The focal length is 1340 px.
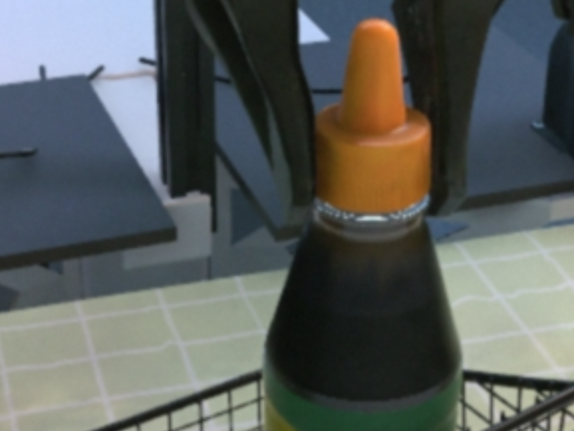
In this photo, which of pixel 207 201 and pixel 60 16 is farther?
pixel 60 16

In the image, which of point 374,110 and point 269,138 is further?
point 269,138

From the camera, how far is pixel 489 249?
821 millimetres

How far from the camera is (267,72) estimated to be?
33.0 centimetres

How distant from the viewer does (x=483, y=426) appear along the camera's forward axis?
669 millimetres

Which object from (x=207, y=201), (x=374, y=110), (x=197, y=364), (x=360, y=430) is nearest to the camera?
(x=374, y=110)

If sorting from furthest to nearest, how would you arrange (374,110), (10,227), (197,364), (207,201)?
(207,201)
(10,227)
(197,364)
(374,110)

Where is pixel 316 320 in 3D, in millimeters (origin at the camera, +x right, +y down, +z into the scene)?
(8, 27, 347)

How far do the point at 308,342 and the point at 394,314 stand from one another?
0.024 metres

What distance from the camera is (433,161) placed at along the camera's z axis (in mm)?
341

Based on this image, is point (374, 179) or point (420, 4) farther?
point (420, 4)

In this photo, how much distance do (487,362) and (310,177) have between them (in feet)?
1.348

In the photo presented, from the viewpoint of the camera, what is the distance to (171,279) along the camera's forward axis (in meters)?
0.940

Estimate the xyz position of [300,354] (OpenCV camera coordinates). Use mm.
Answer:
(4, 37, 351)

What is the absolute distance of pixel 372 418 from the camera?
13.72 inches

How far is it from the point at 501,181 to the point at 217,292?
203 millimetres

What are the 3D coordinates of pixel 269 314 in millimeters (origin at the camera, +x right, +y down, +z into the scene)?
(-10, 56, 754)

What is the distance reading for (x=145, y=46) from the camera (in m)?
1.058

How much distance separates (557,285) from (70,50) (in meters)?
0.454

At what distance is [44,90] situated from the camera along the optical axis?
965 millimetres

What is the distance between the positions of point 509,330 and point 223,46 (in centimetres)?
42.3

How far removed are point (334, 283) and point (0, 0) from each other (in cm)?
86.2

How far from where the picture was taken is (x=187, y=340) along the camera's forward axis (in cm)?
73.0
